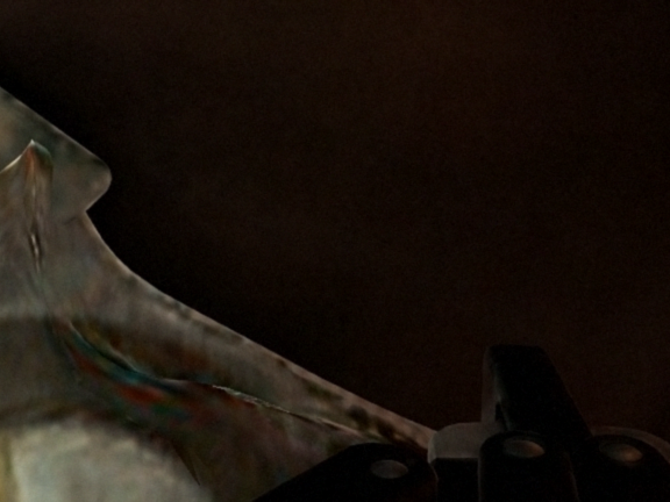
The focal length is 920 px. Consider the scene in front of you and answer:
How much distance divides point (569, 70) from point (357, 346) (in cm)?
9.1

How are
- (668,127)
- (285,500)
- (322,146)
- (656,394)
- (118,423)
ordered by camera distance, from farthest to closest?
(656,394)
(668,127)
(322,146)
(118,423)
(285,500)

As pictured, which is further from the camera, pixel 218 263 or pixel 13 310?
pixel 218 263

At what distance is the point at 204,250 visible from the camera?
0.718ft

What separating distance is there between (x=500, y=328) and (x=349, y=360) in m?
0.049

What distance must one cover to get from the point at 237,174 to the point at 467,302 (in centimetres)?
8.1

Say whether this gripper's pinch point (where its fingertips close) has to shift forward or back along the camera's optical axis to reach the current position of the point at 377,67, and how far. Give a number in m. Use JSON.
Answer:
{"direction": "forward", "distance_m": 0.048}

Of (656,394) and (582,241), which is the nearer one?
(582,241)

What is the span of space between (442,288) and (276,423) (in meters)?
0.089

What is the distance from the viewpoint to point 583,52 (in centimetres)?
24.0

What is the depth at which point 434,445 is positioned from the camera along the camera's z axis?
135 mm

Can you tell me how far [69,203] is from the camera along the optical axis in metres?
0.174

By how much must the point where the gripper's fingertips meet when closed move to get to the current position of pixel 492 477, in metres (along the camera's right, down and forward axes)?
(-0.013, 0.001, -0.054)

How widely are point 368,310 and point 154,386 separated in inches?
3.51

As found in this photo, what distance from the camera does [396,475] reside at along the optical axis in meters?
0.115

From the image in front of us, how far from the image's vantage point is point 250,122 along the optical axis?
21.1cm

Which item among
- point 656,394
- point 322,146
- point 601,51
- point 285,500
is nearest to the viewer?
point 285,500

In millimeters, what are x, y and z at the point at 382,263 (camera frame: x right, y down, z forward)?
(12, 3, 239)

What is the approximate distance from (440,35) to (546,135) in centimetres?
4.4

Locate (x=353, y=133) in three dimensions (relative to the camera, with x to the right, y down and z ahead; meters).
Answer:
(0.004, -0.028, 0.221)

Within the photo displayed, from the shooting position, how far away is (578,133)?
249 millimetres

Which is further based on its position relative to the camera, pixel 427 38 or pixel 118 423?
pixel 427 38

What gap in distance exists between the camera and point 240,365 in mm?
182

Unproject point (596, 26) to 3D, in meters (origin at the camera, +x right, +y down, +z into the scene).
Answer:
(0.067, -0.058, 0.238)

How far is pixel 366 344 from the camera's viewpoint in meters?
0.250

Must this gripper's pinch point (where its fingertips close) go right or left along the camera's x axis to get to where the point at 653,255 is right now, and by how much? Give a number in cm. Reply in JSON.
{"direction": "right", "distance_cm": 6.6}

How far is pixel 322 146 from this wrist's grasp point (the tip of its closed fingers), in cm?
8.0
